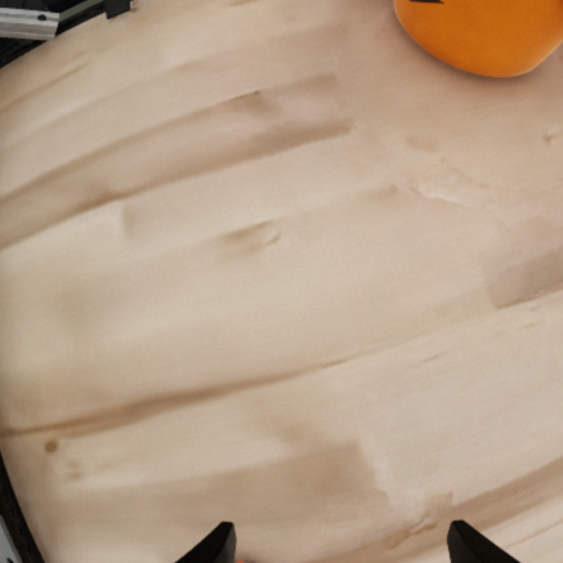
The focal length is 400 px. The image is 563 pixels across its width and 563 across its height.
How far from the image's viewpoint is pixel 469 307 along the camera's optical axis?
0.219 m

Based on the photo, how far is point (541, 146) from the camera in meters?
0.224

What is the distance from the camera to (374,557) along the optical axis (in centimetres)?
20.7

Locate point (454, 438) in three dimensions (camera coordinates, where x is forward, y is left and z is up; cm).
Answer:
(21.1, -10.0, -9.5)

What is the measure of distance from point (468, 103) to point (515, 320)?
0.489 ft

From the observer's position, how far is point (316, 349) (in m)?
0.228

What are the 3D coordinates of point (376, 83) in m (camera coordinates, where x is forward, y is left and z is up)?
(0.244, -0.063, 0.135)

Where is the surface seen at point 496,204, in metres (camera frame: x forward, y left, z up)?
(0.224, -0.135, 0.048)

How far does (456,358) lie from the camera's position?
21.7 cm

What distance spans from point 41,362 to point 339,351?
206 mm

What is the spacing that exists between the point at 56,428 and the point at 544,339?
330 mm

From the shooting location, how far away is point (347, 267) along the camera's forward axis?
23.1cm

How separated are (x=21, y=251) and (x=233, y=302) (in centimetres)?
17.5

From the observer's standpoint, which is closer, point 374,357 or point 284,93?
point 374,357

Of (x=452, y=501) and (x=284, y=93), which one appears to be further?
(x=284, y=93)

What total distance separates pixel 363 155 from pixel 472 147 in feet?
0.241

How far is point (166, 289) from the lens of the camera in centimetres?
24.3

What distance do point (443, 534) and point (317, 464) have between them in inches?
3.73

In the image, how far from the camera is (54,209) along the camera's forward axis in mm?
262

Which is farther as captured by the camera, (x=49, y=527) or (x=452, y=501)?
(x=49, y=527)

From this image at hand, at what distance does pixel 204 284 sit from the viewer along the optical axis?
0.789 ft
